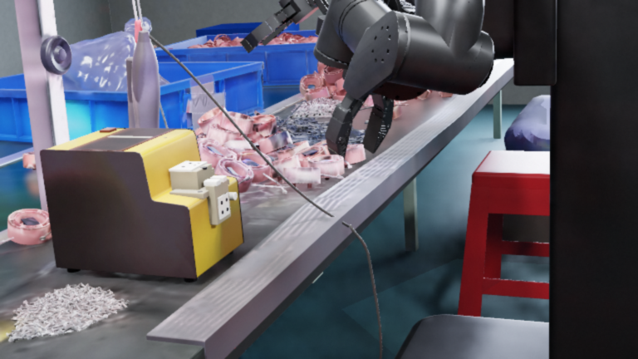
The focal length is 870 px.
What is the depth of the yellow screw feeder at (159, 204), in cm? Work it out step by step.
Physical size ≈ 21.8 cm
Opposite edges: (46, 203), (240, 206)
Size in pixels = √((240 − 46)² + (206 − 203)²) = 194 px
Distance from the camera = focal length × physical size ÷ size in pixels = 870 × 21.8 ÷ 194 = 97.8 cm
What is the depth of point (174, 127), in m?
1.716
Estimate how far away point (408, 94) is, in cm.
106.2
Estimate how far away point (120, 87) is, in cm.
169.7
